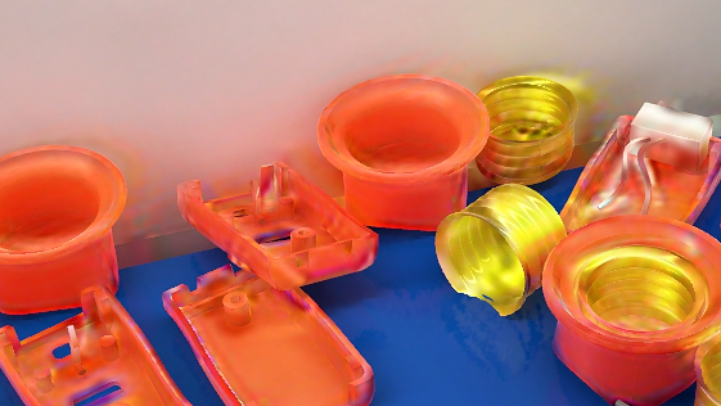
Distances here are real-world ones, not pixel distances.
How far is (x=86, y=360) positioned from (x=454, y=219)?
0.094m

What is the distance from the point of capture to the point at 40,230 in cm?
39.3

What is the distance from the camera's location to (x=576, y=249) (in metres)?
0.351

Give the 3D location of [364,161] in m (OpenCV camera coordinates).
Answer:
(0.001, -0.011, 0.404)

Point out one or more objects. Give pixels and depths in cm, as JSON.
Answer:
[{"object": "loose brass insert", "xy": [498, 242], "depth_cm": 38.4}, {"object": "empty red socket shell", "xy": [408, 136], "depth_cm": 40.8}, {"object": "red plug cover", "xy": [115, 347], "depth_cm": 36.2}]

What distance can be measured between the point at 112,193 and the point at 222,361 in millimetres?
53

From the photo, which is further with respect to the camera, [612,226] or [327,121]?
[327,121]

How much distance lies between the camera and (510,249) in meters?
0.382

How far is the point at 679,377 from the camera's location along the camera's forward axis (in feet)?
1.113

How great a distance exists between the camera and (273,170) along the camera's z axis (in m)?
0.404

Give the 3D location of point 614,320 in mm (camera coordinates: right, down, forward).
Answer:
(60, 28, 360)

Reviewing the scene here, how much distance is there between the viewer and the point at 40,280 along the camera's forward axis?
0.371 m

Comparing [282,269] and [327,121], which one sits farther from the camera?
[327,121]

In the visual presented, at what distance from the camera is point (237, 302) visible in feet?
1.206

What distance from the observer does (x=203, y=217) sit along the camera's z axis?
1.241 ft

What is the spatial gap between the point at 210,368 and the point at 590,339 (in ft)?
0.282

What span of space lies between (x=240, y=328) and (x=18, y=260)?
54 millimetres
